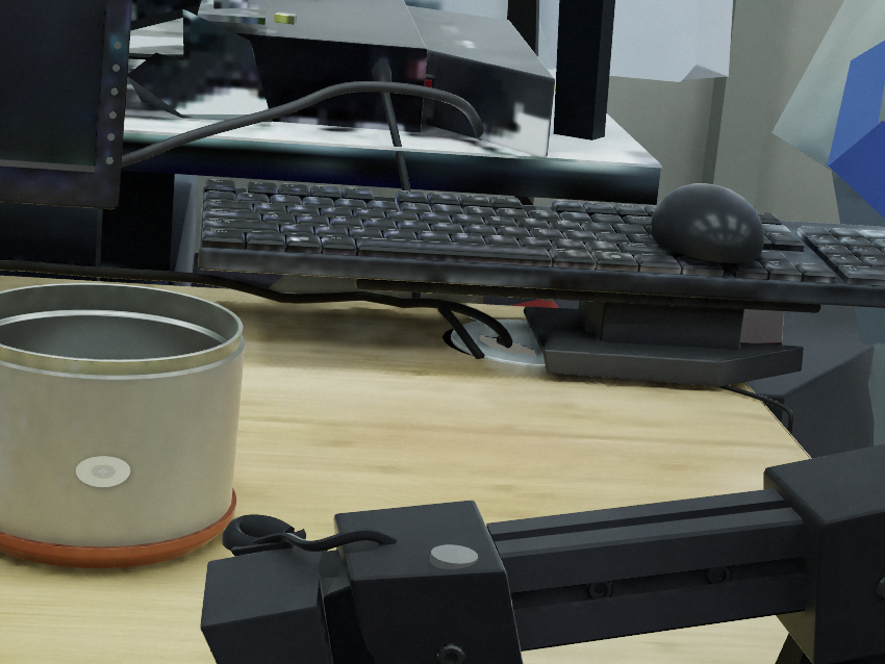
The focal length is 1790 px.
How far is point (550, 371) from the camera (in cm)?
97.8
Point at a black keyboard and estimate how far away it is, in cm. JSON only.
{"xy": [564, 244], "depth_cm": 99.1}
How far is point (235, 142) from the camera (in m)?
1.194
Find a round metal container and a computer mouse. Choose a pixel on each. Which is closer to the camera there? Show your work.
Round metal container: at (74, 465), depth ≈ 67.4 cm
Computer mouse: at (691, 233), depth ≈ 96.9 cm
Comparison: 67.4 < 96.9
Answer: round metal container
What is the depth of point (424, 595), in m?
0.404
